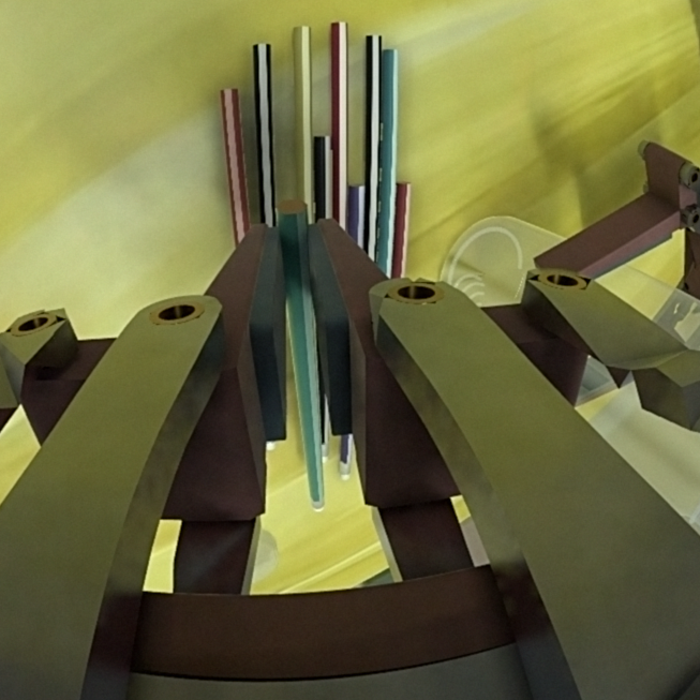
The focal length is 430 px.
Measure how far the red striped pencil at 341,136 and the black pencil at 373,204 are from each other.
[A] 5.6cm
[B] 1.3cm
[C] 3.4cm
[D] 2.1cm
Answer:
C
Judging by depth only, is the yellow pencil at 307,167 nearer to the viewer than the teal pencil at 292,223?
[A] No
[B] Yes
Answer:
A
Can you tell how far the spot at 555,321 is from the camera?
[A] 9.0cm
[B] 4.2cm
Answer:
B
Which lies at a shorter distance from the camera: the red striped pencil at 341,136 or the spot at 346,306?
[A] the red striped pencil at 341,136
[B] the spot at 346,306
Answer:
B
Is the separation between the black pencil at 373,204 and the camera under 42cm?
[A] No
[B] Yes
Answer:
B
